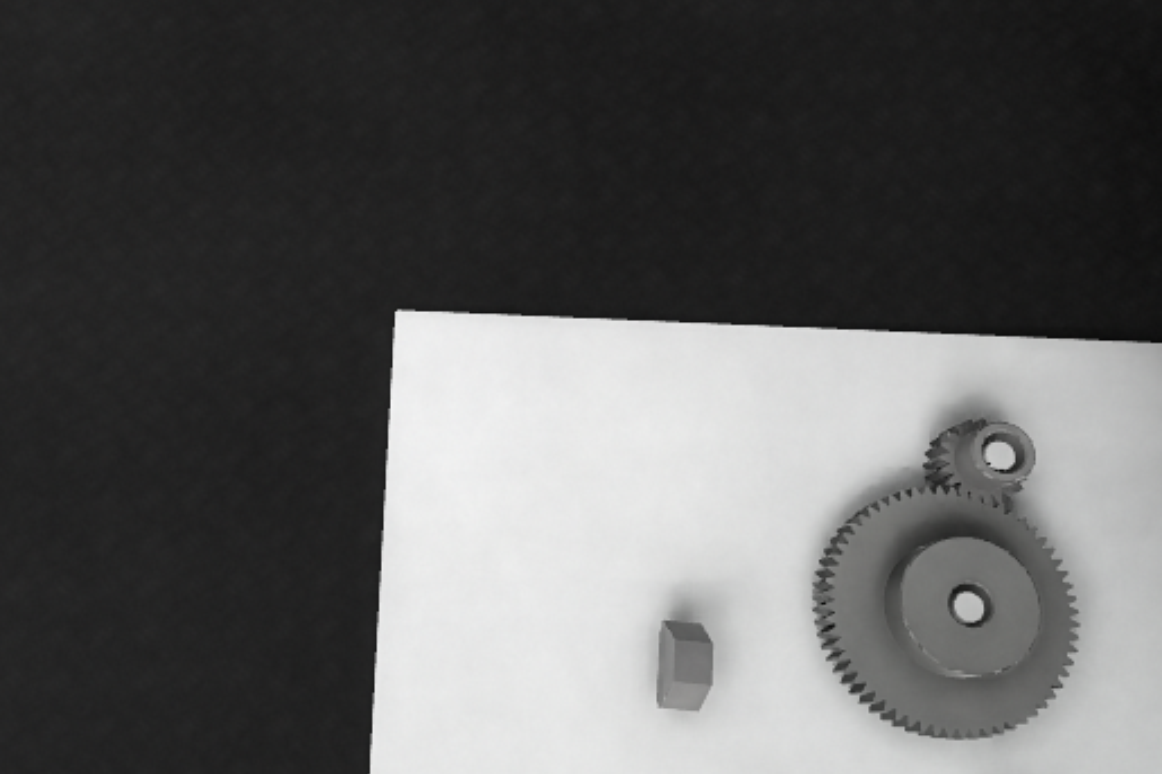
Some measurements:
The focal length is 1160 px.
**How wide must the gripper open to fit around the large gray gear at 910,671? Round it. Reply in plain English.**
6 cm wide.

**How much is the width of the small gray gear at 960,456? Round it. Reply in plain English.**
I'd estimate 3 cm.

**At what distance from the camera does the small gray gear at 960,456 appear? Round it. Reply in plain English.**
29 cm or so.

